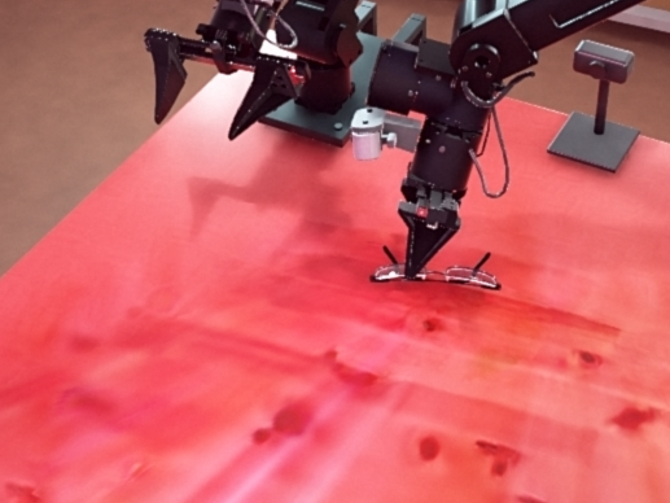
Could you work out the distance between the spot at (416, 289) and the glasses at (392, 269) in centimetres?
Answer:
4 centimeters
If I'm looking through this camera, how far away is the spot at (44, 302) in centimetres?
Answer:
140 centimeters
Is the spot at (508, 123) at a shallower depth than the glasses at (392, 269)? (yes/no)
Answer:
no
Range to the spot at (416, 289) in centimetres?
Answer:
139 centimeters
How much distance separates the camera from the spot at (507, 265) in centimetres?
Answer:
142 centimeters
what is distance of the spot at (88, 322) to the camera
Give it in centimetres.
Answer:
137 centimeters
